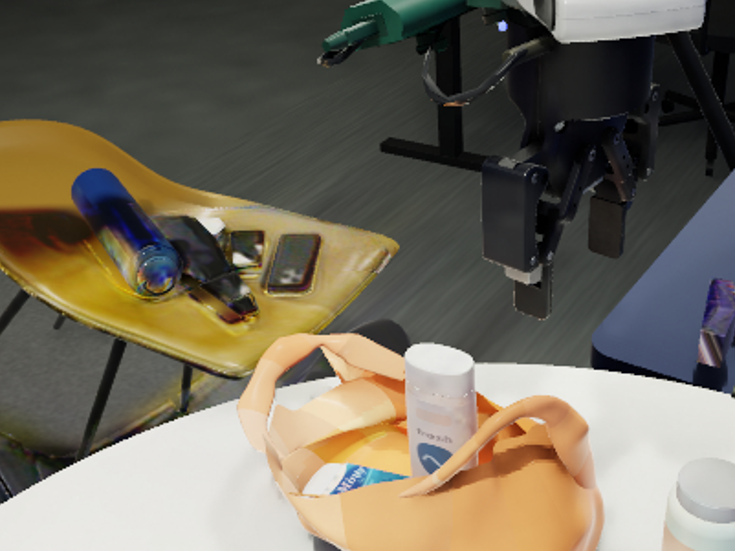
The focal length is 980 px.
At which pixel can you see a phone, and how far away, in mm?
(294, 264), 1571 mm

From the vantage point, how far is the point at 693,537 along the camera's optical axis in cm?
55.0

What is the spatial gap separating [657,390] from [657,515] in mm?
138

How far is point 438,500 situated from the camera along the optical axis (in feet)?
1.875

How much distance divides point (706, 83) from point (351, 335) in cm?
57.0

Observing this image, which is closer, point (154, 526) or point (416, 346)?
point (416, 346)

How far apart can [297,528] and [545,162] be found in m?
0.326

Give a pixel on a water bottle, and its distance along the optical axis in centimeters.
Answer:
(99, 209), 163.9 centimeters

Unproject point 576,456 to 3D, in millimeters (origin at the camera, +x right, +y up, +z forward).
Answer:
(127, -110, 596)

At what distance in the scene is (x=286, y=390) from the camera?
818 mm

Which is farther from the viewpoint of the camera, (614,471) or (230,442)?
(230,442)

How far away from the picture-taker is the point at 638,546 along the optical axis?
64.5 cm

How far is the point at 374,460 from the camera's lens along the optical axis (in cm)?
73.4

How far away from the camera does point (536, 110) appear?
49.8cm

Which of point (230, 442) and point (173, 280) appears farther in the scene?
point (173, 280)

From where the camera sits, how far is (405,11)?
1.601 ft

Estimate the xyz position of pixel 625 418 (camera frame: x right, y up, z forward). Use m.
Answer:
(0.199, -0.110, 0.756)

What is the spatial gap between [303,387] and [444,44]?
37.7cm

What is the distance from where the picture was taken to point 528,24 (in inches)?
19.04
